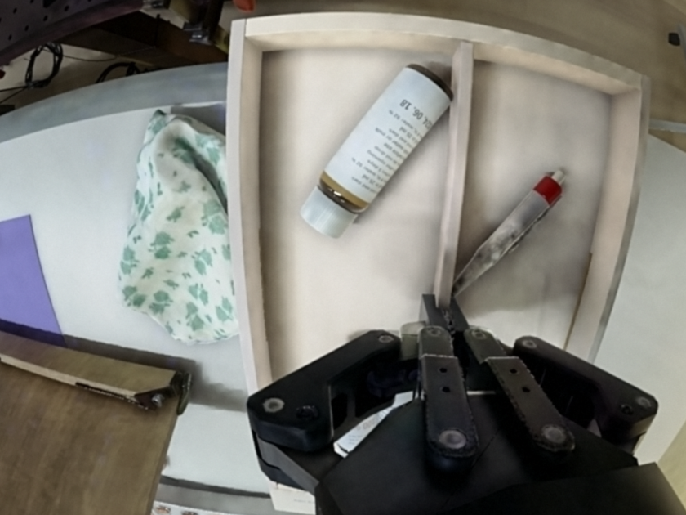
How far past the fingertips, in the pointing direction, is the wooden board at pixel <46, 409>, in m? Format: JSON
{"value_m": 0.027}

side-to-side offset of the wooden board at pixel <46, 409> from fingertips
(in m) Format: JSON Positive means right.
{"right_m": -0.380}

